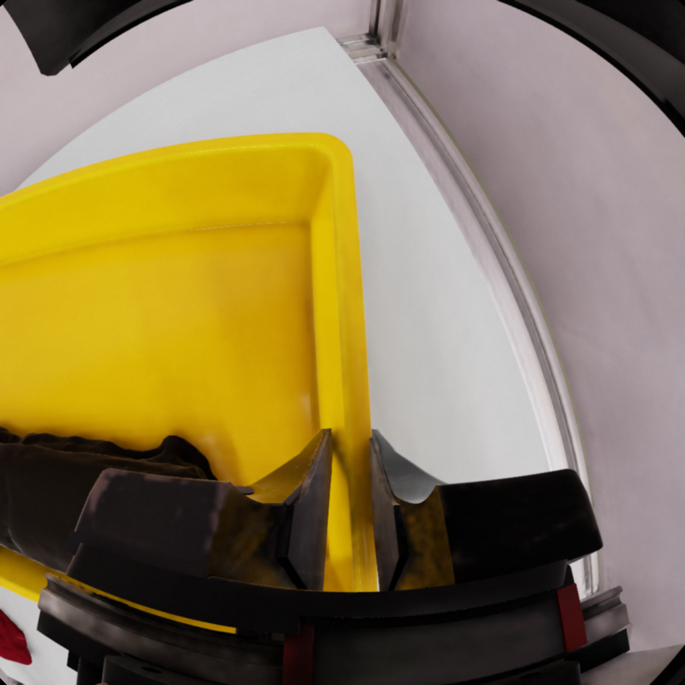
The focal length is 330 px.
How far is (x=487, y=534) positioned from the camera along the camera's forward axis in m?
0.029

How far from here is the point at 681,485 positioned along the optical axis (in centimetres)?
13.2

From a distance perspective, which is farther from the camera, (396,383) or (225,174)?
(396,383)

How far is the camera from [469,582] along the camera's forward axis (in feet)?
0.079

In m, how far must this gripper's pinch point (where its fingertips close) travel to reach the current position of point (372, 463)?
0.034

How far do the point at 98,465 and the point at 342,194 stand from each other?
7.02 inches

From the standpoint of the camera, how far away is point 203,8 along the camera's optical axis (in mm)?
159

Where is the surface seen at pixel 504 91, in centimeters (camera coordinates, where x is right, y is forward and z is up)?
(12.2, 17.8, 19.0)

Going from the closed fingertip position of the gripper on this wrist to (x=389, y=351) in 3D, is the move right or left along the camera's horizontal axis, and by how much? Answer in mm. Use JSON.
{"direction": "right", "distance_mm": 27}

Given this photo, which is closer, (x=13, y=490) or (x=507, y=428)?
(x=13, y=490)

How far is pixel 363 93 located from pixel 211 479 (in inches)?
11.92

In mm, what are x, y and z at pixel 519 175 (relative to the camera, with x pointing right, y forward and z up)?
(144, 218, 136)

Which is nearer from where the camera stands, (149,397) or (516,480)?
(516,480)

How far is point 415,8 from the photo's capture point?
0.630 ft

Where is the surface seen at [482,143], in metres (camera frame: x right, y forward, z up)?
(0.125, 0.240, 0.178)

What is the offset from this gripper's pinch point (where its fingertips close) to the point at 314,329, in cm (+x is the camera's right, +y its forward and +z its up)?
(-1.9, 4.6, 4.5)

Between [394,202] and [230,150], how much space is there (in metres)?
0.120

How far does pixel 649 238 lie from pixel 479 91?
17.8 centimetres

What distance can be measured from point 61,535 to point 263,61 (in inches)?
15.07

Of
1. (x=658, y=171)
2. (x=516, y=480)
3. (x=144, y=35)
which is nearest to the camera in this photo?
(x=516, y=480)

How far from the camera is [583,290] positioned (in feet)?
0.669

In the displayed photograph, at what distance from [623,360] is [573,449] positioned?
8.8cm

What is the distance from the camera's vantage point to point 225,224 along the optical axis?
0.188 metres

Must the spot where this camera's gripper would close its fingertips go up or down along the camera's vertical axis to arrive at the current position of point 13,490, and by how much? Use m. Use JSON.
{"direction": "down", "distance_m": 0.046}

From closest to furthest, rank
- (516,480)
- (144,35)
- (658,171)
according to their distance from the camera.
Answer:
1. (516,480)
2. (658,171)
3. (144,35)

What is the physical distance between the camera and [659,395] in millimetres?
150

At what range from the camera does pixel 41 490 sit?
0.111 metres
